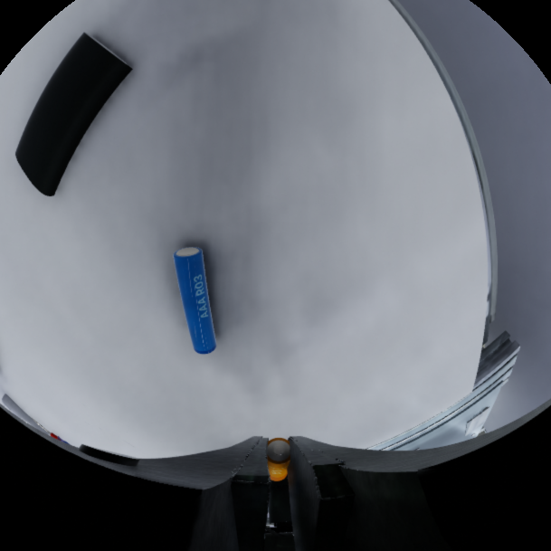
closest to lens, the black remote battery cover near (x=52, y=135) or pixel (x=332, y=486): pixel (x=332, y=486)
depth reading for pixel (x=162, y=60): 4.7 cm
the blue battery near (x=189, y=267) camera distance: 7.1 cm
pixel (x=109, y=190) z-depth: 6.7 cm
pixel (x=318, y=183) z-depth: 7.1 cm
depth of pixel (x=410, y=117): 5.9 cm
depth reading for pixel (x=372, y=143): 6.5 cm
